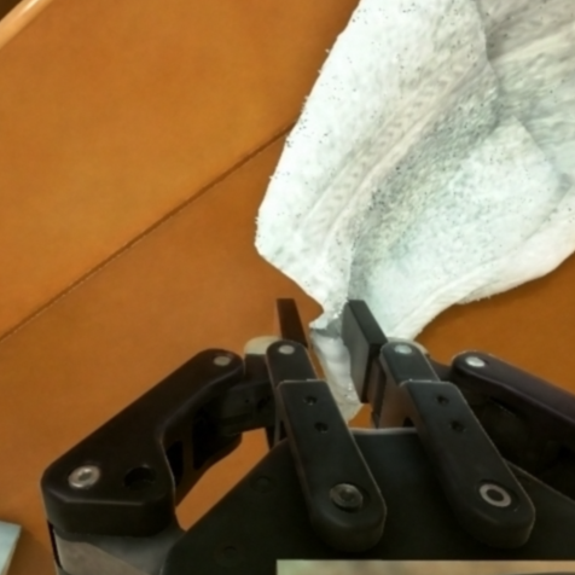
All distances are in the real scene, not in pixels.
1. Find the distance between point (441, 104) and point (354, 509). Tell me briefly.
roughly 0.133 metres
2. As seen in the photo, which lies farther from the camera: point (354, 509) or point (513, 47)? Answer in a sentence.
Point (513, 47) lies farther out.
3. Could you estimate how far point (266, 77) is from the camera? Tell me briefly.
0.174 metres, roughly.
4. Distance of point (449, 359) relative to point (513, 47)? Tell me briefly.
~0.138 metres
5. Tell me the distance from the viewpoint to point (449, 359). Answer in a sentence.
Its depth is about 0.237 metres.
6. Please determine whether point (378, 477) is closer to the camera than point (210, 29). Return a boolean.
true
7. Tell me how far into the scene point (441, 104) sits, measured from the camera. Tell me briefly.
Depth: 0.156 metres.
